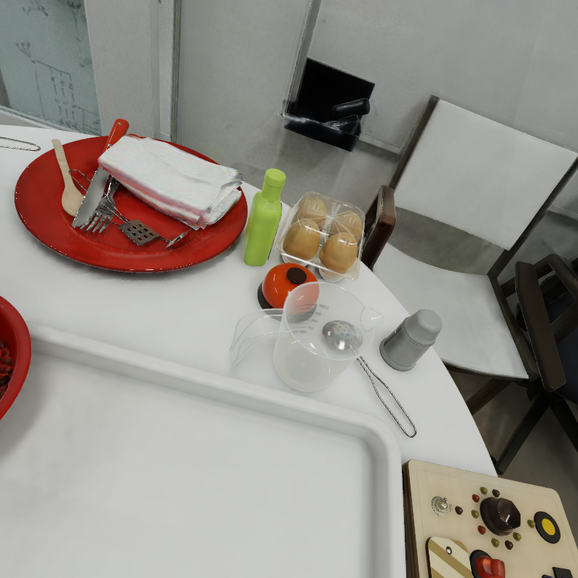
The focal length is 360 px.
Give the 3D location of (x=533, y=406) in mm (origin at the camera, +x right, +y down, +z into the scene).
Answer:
(814, 392, 1175)

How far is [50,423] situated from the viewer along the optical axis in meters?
0.28

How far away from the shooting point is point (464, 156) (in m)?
1.03

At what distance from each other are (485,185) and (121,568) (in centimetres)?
118.1

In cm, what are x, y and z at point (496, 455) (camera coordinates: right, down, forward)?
(70.0, 56.3, 119.4)

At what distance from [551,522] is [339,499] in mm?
182

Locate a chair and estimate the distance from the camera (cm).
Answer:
(491, 205), 107.8 cm

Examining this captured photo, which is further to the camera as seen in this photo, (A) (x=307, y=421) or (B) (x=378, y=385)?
(B) (x=378, y=385)

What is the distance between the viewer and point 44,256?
1.237ft

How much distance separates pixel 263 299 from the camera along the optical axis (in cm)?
40.2

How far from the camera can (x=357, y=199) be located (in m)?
1.29

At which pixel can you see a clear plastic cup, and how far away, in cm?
(317,323), 37.3 cm

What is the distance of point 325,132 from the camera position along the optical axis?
3.413 feet

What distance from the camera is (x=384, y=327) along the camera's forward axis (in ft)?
1.43

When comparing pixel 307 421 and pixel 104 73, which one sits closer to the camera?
pixel 307 421

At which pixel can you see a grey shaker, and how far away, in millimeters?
[393, 348], 387 millimeters

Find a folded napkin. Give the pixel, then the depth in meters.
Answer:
(172, 169), 0.467 meters

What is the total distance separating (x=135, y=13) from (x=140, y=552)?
1113 millimetres

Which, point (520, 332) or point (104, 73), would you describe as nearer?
point (520, 332)

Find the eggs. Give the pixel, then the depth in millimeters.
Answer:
[302,234], 410 millimeters

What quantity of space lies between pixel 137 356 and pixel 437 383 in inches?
12.35

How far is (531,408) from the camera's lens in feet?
3.85
